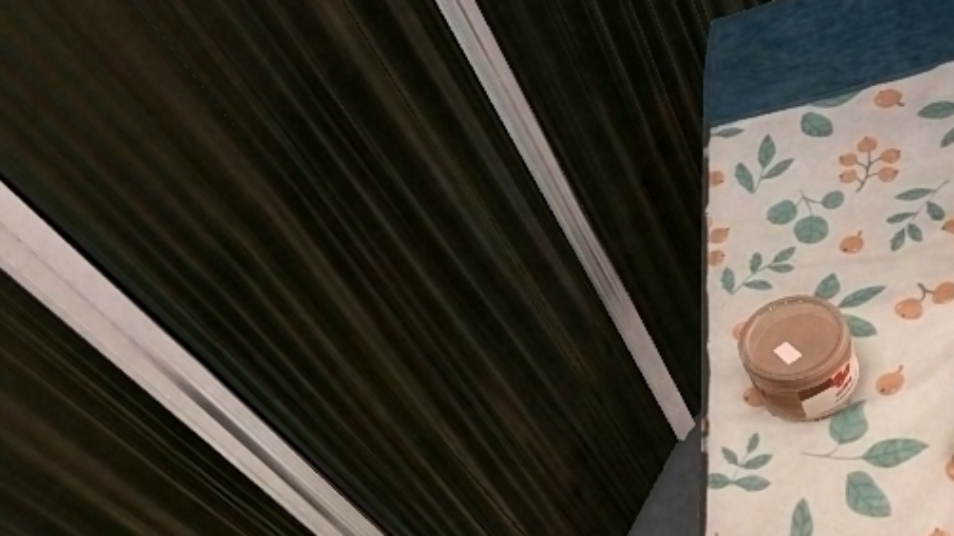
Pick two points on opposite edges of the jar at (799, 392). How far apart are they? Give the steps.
Real size ~ 7.8 cm
Endpoints: (764, 405), (858, 373)
Apparent size = sqrt((858 - 764)**2 + (405 - 373)**2) = 99 px
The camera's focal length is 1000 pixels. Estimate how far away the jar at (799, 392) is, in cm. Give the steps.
Distance from the camera = focal length * real size / apparent size = 1000 * 7.8 / 99 = 78.8 cm
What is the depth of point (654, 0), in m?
1.297
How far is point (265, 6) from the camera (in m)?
0.951
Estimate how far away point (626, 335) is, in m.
1.529
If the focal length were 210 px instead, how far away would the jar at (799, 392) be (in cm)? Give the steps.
Distance from the camera = focal length * real size / apparent size = 210 * 7.8 / 99 = 16.5 cm
